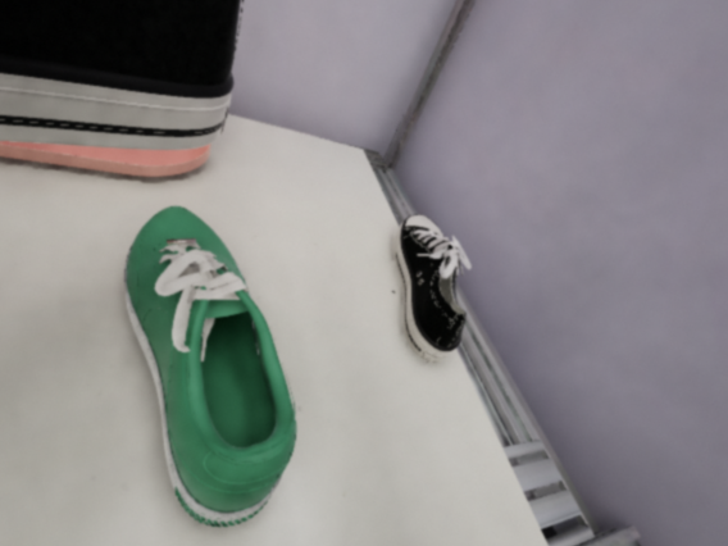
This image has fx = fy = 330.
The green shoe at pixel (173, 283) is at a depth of 7.9 inches.
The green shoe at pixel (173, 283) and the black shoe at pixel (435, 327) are 9.8 inches apart.
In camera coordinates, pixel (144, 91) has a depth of 4.6 inches.
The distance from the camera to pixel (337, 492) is 9.9 inches.
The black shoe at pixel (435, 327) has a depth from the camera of 13.8 inches.
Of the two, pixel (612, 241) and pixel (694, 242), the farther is pixel (612, 241).
